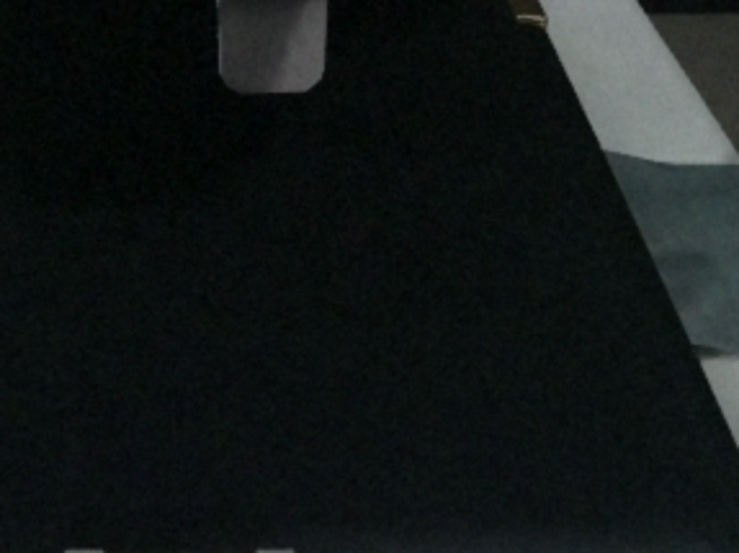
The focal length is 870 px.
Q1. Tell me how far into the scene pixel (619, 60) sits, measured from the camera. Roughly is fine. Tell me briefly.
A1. That's 0.22 m.

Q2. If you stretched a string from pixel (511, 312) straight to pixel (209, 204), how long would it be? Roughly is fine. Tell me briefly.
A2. Approximately 0.06 m.

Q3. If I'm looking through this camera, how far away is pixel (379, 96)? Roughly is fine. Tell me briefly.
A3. It's 0.18 m away.

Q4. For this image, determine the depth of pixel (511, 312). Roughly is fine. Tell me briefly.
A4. 0.15 m from the camera.

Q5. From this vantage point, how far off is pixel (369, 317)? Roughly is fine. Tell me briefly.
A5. 0.15 m from the camera.

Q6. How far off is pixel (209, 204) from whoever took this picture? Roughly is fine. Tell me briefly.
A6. 0.16 m, roughly.

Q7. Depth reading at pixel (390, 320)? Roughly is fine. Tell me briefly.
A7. The camera is 0.15 m from pixel (390, 320).

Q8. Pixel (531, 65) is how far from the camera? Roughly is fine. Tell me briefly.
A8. Roughly 0.20 m from the viewpoint.

